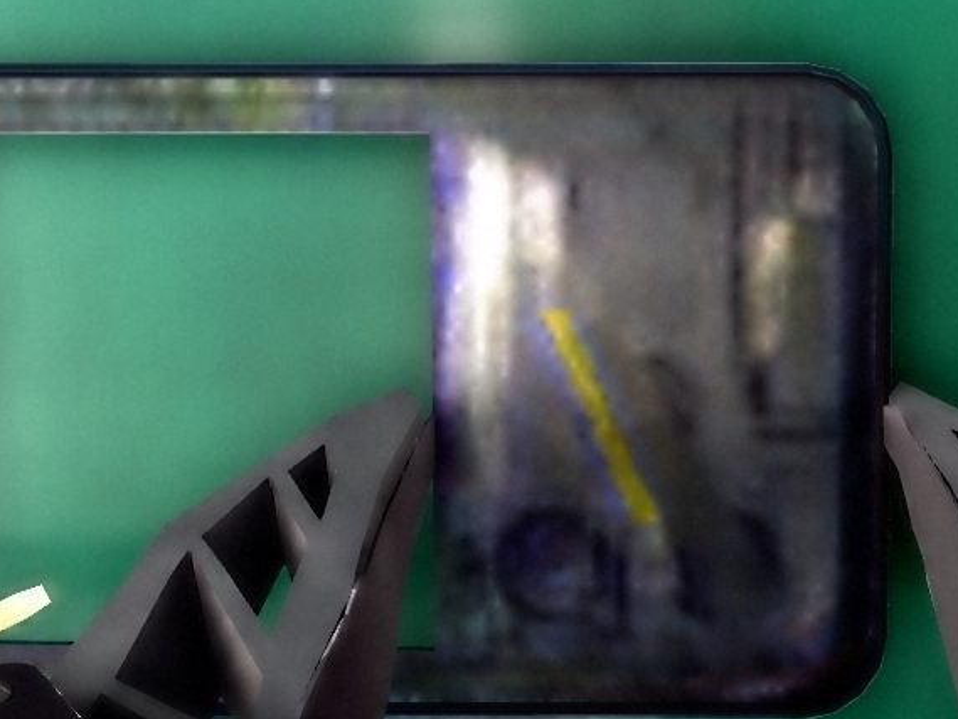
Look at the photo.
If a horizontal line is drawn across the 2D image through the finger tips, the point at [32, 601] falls below it.
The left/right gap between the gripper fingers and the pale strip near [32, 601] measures 0.088 meters left.
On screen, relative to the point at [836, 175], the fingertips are lower.
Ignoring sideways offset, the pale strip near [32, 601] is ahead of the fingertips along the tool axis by 0.008 meters.
